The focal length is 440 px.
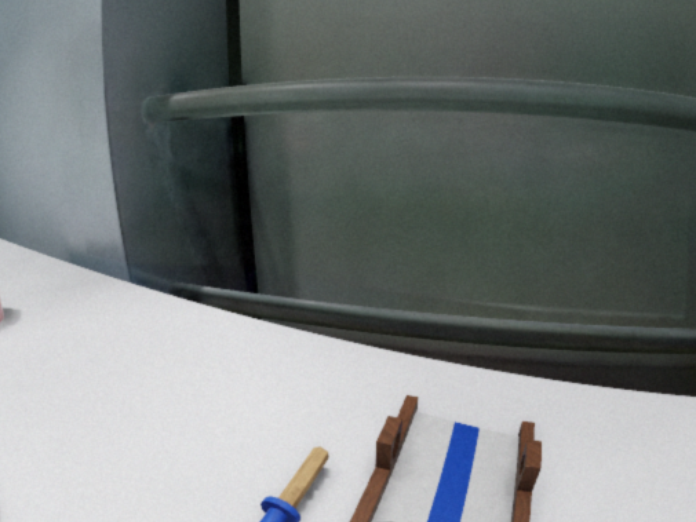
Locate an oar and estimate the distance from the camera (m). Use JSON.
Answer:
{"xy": [309, 471], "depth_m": 0.229}

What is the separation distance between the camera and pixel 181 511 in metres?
0.214

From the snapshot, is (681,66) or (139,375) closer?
(139,375)

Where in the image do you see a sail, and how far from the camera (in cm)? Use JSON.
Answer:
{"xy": [425, 485], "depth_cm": 23.4}

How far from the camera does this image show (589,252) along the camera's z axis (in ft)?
2.833

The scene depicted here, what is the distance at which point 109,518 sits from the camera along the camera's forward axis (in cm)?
20.0

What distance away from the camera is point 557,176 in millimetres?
830

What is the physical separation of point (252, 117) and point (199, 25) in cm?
25.5

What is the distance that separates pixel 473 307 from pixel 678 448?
76.1cm

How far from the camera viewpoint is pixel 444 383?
334 millimetres

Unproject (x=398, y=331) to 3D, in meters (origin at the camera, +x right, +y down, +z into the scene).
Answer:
(0.086, 0.119, 0.727)

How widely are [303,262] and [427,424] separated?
0.810 m

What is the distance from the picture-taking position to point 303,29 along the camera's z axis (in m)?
0.865

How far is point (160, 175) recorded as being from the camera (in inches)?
31.32

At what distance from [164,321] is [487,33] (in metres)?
0.782

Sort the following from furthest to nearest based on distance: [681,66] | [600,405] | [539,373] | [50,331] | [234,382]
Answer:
[539,373], [681,66], [50,331], [234,382], [600,405]

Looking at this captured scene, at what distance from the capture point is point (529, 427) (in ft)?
0.851

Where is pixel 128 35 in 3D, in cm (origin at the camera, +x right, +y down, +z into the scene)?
(-39.3, -40.3, 64.1)

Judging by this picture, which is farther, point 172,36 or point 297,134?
point 297,134
